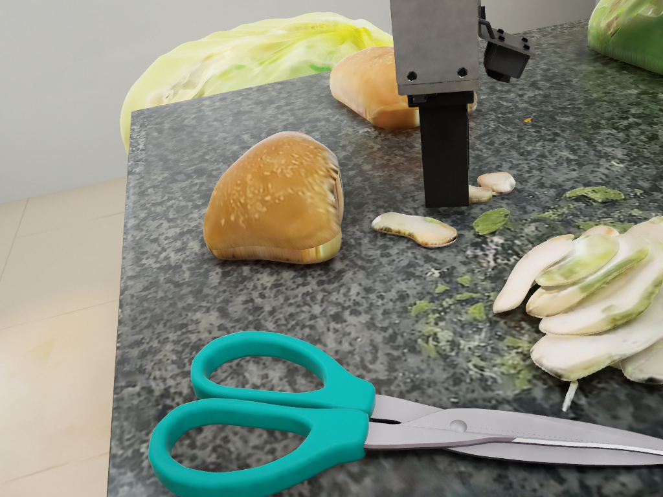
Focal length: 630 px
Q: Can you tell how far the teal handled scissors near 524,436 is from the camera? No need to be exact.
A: The teal handled scissors near 524,436 sits about 26 centimeters away.
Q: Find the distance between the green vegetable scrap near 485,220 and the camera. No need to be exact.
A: Maybe 41 centimeters.
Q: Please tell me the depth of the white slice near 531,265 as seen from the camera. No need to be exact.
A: The depth is 34 centimeters.
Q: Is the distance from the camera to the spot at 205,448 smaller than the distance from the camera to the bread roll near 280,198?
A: yes
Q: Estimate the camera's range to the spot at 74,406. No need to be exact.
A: The spot at 74,406 sits about 151 centimeters away.
